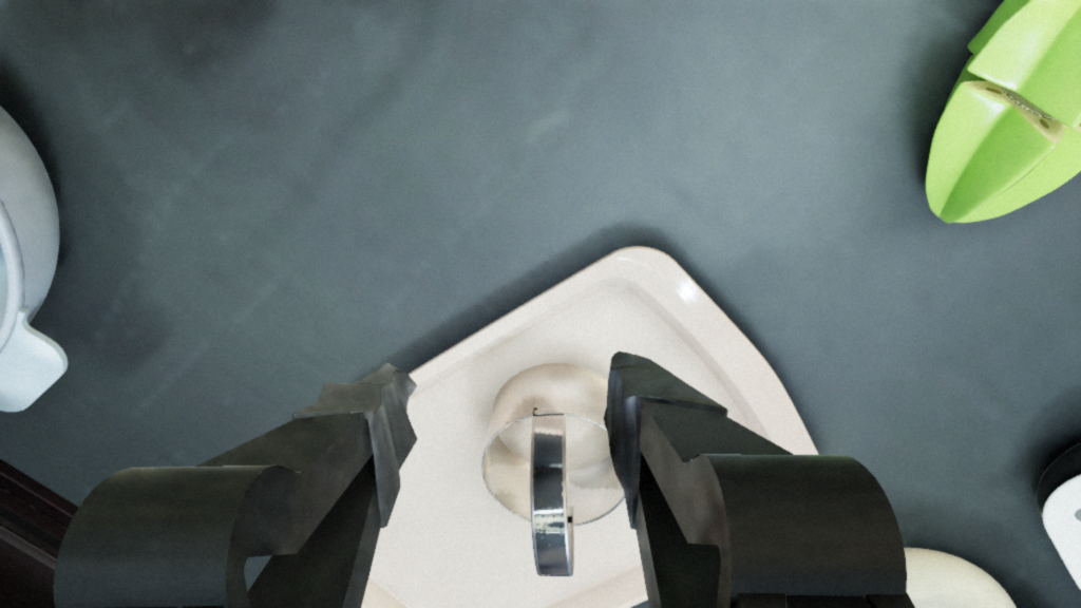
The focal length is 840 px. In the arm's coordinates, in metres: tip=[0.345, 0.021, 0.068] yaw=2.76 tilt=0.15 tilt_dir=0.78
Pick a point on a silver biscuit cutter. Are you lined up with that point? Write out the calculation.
Silver biscuit cutter: at (522, 486)
Going straight down, the gripper lands at: (549, 158)
Error right in the image: about -0.009 m
Error up in the image: about -0.131 m
Image right, in the arm's axes = (cos(yaw), sin(yaw)) = (cos(2.76), sin(2.76)) = (-0.928, 0.372)
Image up, in the arm's axes = (-sin(yaw), cos(yaw)) = (-0.372, -0.928)
Move = error right * image right + error up * image up = -0.009 * (-0.928, 0.372) + (-0.131) * (-0.372, -0.928) = (0.057, 0.118) m
Target = tip + move = (0.345, 0.021) + (0.057, 0.118) = (0.402, 0.139) m
Distance to move = sqrt(0.057^2 + 0.118^2) = 0.131 m
Lined up (within 0.02 m)? 0.131 >= 0.02, so no
